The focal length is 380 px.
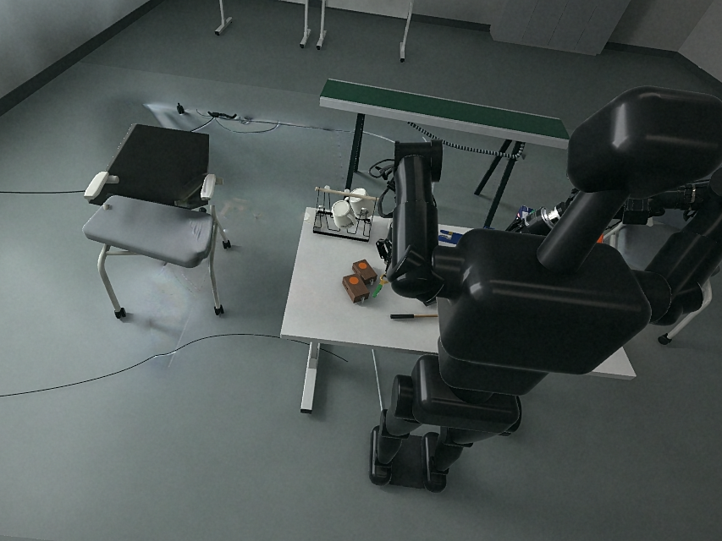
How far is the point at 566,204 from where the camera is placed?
90.2 centimetres

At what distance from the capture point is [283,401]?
5.692ft

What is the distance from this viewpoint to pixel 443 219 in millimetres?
2793

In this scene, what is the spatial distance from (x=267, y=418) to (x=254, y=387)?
165mm

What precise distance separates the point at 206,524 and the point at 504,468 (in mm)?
1254

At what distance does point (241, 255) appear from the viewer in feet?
7.488

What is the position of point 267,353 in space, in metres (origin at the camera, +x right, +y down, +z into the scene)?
(-0.478, 0.422, 1.881)

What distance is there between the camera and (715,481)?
181.1 cm

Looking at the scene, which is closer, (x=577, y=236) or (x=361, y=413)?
(x=577, y=236)

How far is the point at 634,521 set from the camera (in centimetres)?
164.3

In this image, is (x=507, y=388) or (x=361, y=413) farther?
(x=361, y=413)

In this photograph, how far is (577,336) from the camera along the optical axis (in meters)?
0.680

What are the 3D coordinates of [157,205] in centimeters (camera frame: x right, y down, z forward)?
(-100.4, -31.9, 180.3)

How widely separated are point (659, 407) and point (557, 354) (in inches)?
71.90

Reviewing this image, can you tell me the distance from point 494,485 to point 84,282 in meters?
2.286

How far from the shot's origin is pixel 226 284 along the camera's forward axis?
212.4 cm

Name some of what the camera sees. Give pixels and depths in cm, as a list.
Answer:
- black wire cup rack [329, 190]: 133.2 cm
- chair [158, 164]: 178.9 cm
- long green-topped table [424, 114]: 225.8 cm

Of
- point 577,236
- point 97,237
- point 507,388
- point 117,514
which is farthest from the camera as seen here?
point 97,237
